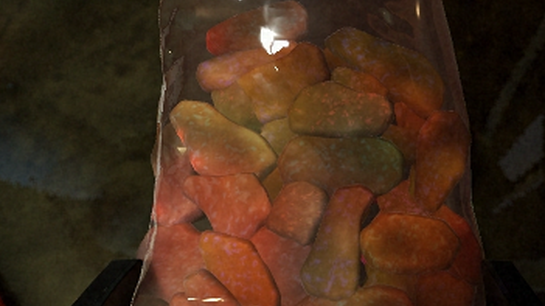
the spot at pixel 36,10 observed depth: 17 cm
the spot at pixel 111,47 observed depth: 17 cm
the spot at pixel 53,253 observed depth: 15 cm
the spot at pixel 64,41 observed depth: 17 cm
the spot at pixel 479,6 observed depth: 15 cm
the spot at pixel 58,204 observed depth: 15 cm
